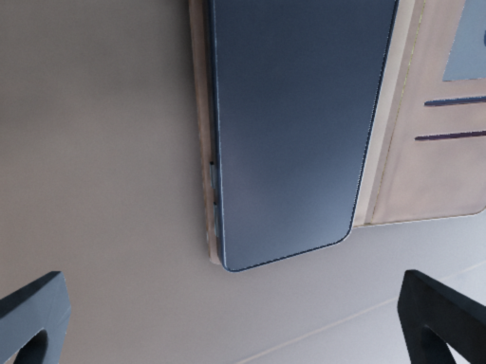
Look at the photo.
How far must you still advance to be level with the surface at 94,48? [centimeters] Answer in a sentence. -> Moving straight along its axis, the tool tip reaches the level of the surface at 94,48 after 7.4 cm.
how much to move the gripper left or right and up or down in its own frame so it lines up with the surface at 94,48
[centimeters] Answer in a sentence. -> The alignment correction needed for the surface at 94,48 in gripper coordinates is 5.0 cm to the left and 4.9 cm up.
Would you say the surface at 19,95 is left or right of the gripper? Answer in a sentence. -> With respect to the fingers, the surface at 19,95 is located on the left.
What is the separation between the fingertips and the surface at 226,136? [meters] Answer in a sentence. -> The straight-line distance between the gripper tips and the surface at 226,136 is 0.082 m.
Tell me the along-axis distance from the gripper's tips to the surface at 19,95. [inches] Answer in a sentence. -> Moving straight along its axis, the tool tip reaches the level of the surface at 19,95 after 2.6 in.
